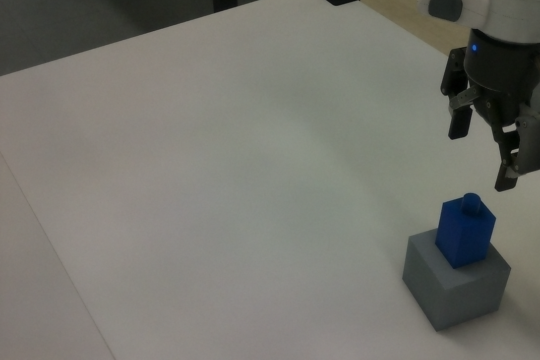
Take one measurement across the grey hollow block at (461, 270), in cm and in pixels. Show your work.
Physical size ≈ 12.8 cm
Edges: (408, 289), (502, 256)
Size in pixels = √((502 − 408)² + (289 − 256)²) = 100 px
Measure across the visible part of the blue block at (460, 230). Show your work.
Physical size ≈ 6.2 cm
Edges: (438, 226), (491, 236)
Size in pixels = √((491 − 438)² + (236 − 226)²) = 54 px
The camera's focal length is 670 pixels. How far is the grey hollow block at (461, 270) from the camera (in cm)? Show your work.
Distance = focal length × physical size / size in pixels = 670 × 12.8 / 100 = 85.8 cm
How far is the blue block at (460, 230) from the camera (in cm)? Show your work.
Distance = focal length × physical size / size in pixels = 670 × 6.2 / 54 = 76.9 cm
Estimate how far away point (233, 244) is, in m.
0.926
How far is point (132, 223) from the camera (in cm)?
95.2
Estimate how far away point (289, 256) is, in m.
0.911
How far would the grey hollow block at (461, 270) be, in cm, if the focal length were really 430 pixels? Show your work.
Distance = focal length × physical size / size in pixels = 430 × 12.8 / 100 = 55.0 cm
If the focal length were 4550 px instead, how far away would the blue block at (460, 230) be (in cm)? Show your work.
Distance = focal length × physical size / size in pixels = 4550 × 6.2 / 54 = 522.4 cm
